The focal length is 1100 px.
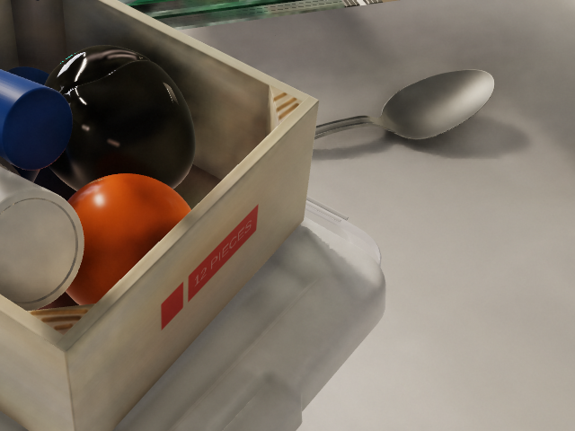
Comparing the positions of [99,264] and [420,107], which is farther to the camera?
[420,107]

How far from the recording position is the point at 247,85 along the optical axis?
387 millimetres

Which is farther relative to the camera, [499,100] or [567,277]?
[499,100]

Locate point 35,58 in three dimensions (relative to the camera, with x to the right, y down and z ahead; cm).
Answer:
(-10.0, -6.2, 43.7)

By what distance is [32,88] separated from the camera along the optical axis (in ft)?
1.177

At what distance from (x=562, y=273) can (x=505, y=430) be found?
0.400 feet

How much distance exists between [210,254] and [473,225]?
1.002 feet

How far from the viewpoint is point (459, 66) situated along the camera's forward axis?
74.9cm

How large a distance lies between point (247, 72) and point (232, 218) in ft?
0.189

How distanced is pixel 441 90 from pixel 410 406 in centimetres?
24.7

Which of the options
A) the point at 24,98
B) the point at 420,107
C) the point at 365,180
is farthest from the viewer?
the point at 420,107

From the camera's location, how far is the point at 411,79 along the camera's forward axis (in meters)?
0.731

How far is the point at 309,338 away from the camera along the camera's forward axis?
38.3cm

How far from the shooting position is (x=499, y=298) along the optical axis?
59.2cm

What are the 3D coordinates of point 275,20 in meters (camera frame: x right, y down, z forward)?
(-0.008, -0.135, 0.760)

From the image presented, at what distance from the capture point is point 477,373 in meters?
0.551

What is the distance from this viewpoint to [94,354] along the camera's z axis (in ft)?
1.035
